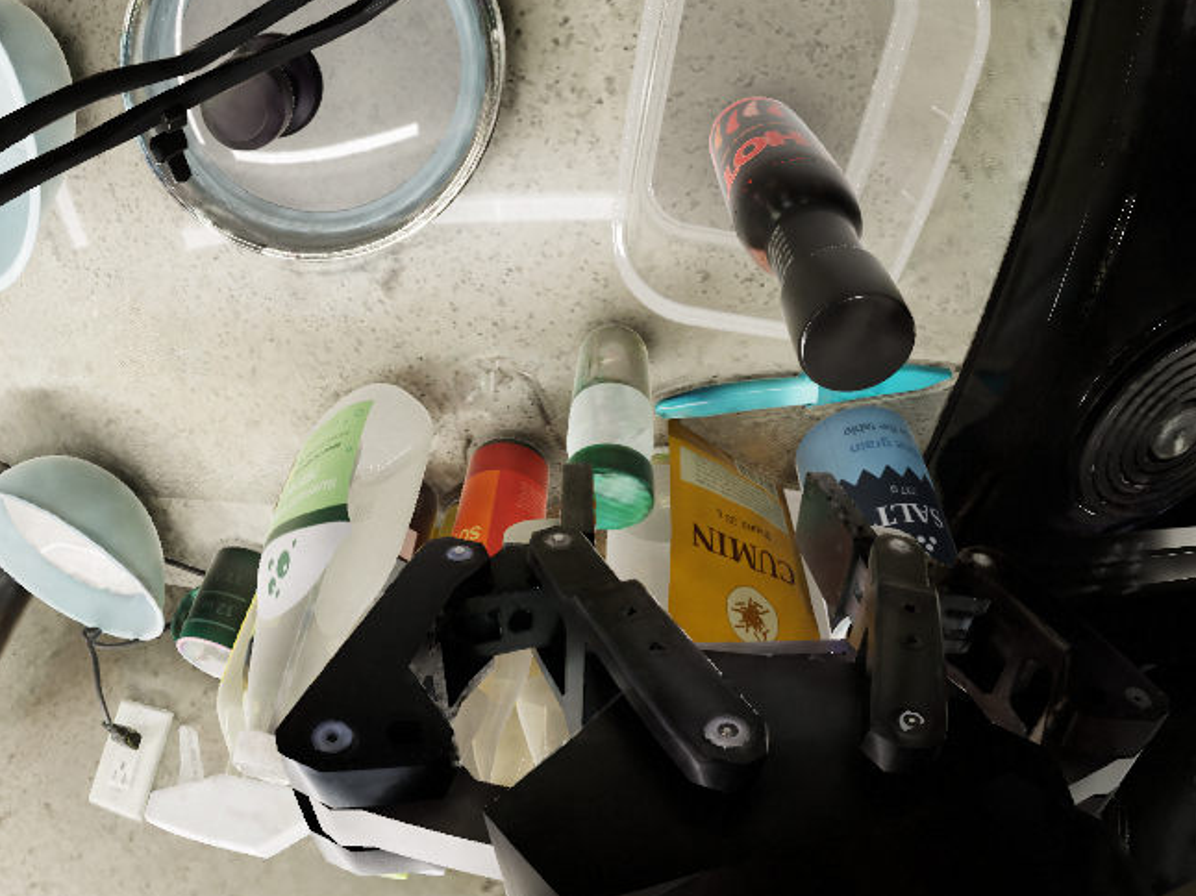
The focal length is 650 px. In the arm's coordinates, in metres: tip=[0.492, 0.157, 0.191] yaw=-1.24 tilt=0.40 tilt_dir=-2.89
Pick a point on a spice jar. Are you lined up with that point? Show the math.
Spice jar: at (621, 354)
Going straight down, the gripper lands at: (663, 210)
Offset right in the picture ≈ -0.016 m
Offset up in the picture ≈ -0.069 m
Picture right, in the arm's axes = (cos(yaw), sin(yaw)) = (cos(-1.24), sin(-1.24)) = (0.325, -0.946)
Picture up, in the arm's axes = (-sin(yaw), cos(yaw)) = (0.946, 0.325)
Move = offset right · picture right + offset up · picture up = -0.016 · (0.325, -0.946) + (-0.069) · (0.946, 0.325) = (-0.070, -0.007) m
Goal = tip + move = (0.492, 0.157) + (-0.070, -0.007) = (0.422, 0.150) m
Distance to move = √((-0.070)² + (-0.007)²) = 0.070 m
Lined up (within 0.02 m)? 0.070 ≥ 0.02, so no
